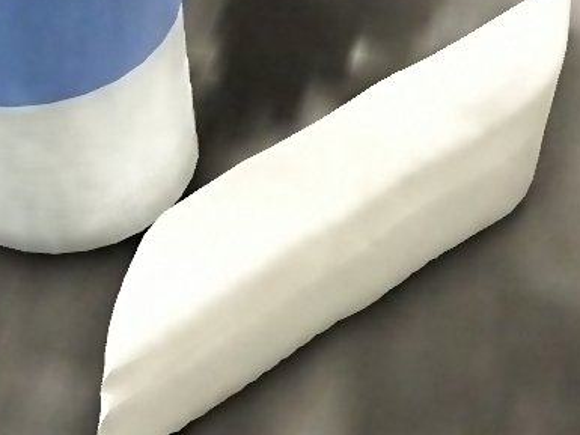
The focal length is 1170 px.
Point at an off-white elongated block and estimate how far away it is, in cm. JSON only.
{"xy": [439, 125], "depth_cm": 29.0}
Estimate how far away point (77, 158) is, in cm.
26.1
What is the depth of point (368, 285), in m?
0.285
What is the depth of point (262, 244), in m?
0.268
